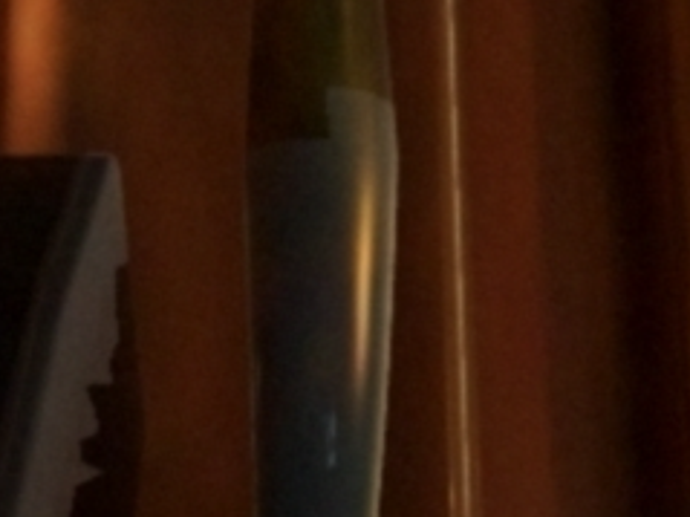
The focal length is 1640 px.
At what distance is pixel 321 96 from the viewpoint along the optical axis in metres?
0.110

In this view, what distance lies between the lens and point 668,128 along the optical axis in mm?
147

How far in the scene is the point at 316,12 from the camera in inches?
4.43

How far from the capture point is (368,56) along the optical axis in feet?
0.369

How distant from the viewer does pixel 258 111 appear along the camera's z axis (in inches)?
4.42

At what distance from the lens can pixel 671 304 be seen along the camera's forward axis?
0.144m

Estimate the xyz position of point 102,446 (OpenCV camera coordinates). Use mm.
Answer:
(-13, 10, 86)

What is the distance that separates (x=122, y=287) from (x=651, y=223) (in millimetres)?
68

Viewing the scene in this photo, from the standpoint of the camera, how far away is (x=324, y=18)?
112 millimetres

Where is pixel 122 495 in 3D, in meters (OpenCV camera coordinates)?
(-0.012, 0.013, 0.092)

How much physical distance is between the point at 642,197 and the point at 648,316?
11 mm

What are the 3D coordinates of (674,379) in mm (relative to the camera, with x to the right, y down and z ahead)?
(29, 11, 143)

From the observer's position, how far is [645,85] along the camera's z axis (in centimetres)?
15.0

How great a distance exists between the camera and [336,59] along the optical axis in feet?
0.365
